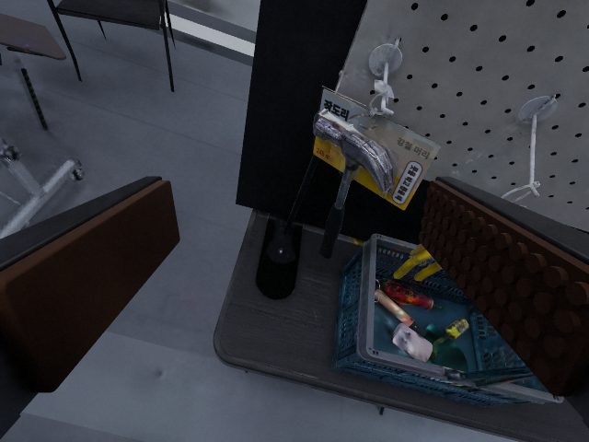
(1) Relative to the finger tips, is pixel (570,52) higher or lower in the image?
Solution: higher
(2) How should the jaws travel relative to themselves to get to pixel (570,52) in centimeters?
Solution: 24.9 right, 7.2 up, 21.0 forward
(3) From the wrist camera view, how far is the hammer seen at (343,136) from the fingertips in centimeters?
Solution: 22.8
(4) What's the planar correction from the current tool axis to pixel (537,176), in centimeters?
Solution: 31.3 right, 6.0 down
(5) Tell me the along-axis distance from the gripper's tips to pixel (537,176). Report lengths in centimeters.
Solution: 27.9
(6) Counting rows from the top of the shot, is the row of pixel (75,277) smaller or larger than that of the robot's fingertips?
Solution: larger
